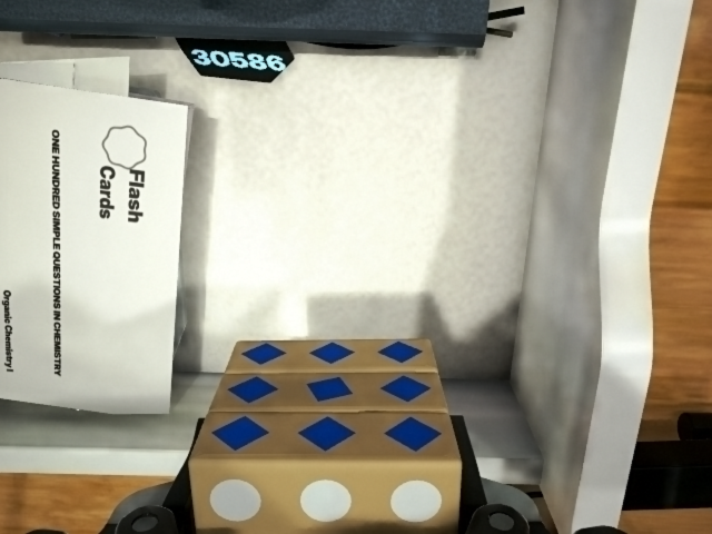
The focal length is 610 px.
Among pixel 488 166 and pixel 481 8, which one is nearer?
pixel 481 8

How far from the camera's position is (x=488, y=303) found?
281 mm

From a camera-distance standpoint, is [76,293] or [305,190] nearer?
[76,293]

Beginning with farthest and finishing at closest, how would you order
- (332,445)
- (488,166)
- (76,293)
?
(488,166) > (76,293) > (332,445)

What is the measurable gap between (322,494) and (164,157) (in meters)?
0.145

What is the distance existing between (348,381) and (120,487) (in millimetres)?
885

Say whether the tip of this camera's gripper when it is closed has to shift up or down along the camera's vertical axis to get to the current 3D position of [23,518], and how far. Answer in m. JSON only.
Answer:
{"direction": "down", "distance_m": 0.333}

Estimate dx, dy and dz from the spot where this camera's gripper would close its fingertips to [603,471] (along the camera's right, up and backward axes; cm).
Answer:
(8.7, -1.8, -2.4)

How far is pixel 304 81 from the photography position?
0.810 feet

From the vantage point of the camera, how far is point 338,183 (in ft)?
0.857

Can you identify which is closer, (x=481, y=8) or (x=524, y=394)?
(x=481, y=8)

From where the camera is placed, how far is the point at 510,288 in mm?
278

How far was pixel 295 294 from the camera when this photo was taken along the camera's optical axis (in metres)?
0.279

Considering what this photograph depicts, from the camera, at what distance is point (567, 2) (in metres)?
0.227

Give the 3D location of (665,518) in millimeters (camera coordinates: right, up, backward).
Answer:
(468, -381, -927)

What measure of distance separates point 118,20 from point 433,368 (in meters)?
0.163

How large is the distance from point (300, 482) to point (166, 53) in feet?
0.611

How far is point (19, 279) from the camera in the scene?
23.5 cm

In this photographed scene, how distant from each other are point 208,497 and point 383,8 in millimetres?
169

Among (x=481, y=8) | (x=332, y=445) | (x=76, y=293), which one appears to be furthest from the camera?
(x=76, y=293)

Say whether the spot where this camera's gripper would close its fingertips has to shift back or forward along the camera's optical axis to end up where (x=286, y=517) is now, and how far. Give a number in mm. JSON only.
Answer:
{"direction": "back", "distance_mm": 51}

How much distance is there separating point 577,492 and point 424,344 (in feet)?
0.276

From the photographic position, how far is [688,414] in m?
0.840

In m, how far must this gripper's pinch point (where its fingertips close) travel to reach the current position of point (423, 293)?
0.114

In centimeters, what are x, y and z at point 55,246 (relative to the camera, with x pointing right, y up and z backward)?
(-11.4, 0.8, -23.1)

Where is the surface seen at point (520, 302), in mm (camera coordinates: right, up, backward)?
(75, -16, -280)

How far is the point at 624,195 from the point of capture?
19.0cm
